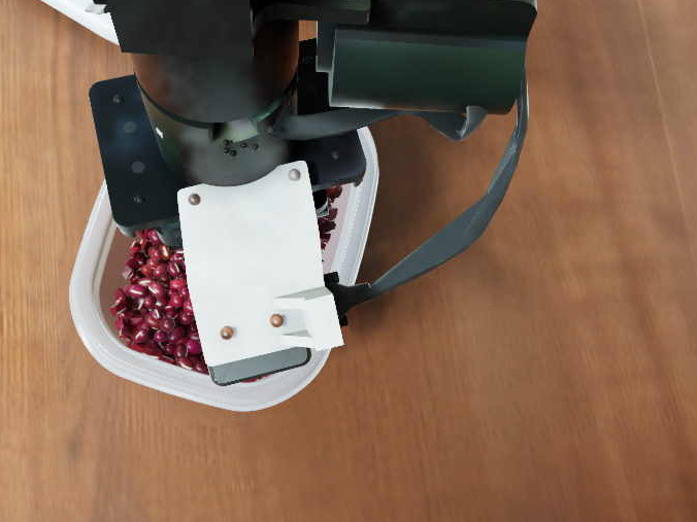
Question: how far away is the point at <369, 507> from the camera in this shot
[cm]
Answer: 46.4cm.

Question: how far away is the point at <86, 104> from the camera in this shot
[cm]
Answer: 50.2cm.

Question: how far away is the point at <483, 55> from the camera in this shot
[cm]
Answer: 27.9cm.

